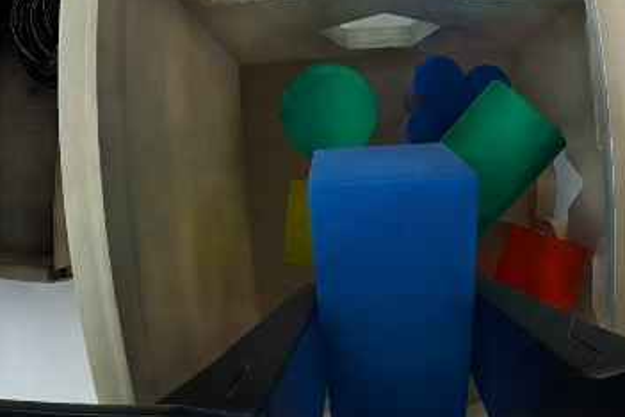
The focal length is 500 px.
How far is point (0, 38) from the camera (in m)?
0.18
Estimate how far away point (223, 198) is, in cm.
16.7
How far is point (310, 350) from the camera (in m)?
0.08
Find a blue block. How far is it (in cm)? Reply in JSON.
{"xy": [399, 264], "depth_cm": 8.8}
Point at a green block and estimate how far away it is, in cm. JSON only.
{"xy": [337, 89], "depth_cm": 14.5}
